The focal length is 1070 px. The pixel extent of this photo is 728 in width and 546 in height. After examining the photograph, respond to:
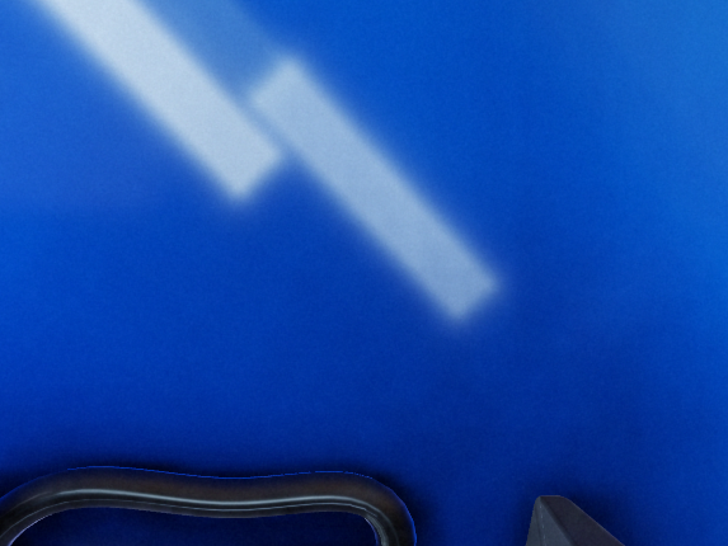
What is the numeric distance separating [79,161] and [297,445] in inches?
1.42

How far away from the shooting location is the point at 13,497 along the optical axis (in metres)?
0.105

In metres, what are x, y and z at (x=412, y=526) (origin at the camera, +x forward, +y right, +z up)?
(0.109, 0.005, -0.026)

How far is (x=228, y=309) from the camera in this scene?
10.5 cm

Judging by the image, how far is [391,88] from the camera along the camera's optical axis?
0.330ft

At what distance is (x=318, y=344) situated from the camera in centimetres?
10.7

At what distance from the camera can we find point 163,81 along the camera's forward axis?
9.9 cm

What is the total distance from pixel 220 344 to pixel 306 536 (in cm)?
2.3

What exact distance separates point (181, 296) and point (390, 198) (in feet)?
0.074

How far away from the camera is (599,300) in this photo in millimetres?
108

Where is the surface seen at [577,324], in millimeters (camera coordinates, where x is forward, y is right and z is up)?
(108, 21, -5)

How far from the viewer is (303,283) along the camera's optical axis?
10.5cm

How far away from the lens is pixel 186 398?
0.107 m

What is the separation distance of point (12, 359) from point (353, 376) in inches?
1.34
